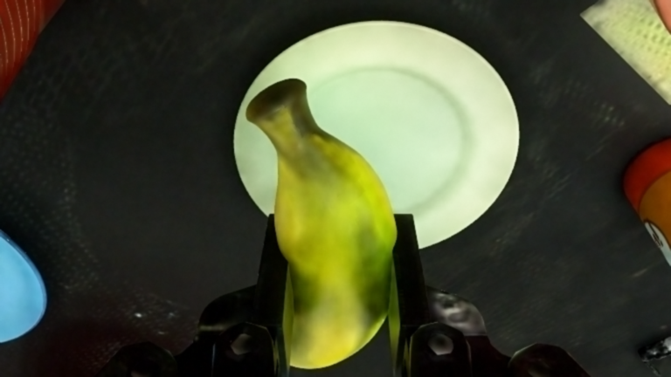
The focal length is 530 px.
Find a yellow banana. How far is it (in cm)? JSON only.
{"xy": [317, 185], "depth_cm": 11.4}
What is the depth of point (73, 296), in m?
0.25
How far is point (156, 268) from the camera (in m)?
0.23
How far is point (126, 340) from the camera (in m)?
0.27
